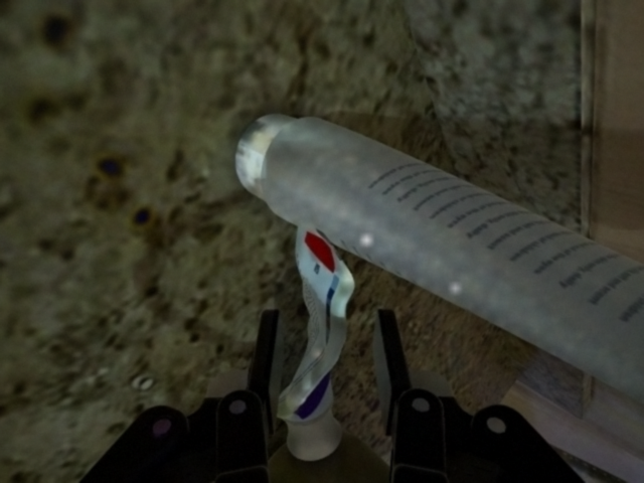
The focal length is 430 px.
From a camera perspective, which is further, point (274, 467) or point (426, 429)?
point (274, 467)

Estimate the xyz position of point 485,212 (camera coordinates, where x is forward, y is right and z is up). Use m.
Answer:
(0.098, 0.038, 0.007)

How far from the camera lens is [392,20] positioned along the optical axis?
19.0 centimetres

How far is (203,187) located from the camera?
0.534ft

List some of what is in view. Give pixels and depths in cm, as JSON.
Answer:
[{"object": "white tube", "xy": [517, 270], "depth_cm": 8.2}, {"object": "toothpaste tube", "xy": [324, 267], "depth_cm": 16.3}]

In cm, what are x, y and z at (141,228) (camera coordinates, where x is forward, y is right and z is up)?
(15.3, -6.5, 0.4)

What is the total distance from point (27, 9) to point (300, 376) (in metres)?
0.16

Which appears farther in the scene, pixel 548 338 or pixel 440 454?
pixel 440 454

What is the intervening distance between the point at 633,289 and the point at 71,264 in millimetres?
154

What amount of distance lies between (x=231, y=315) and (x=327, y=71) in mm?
114

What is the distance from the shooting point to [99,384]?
0.545ft

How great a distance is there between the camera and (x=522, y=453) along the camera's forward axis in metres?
0.10

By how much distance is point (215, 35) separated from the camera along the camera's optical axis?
0.14 m

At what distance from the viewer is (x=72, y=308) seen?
14.9 cm

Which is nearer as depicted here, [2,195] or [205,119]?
[2,195]

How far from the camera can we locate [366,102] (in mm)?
198

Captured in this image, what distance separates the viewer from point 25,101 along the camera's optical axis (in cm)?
11.9
